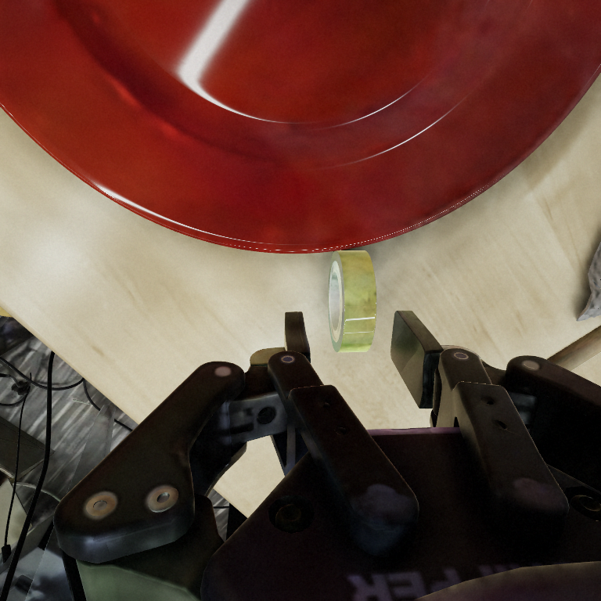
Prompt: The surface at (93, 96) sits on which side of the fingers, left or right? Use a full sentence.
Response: To line up with the surface at (93, 96), the gripper must shift left.

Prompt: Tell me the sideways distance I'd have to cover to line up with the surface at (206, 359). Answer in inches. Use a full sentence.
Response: In the left-right direction, the surface at (206, 359) is displaced from the claw by 2.6 inches to the left.

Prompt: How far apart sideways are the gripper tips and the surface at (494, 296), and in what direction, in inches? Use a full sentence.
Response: The lateral offset of the surface at (494, 296) from the gripper fingertips is 3.4 inches to the right.

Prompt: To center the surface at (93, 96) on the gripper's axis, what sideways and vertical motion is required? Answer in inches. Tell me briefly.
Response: It's 3.7 inches to the left and 3.5 inches up.

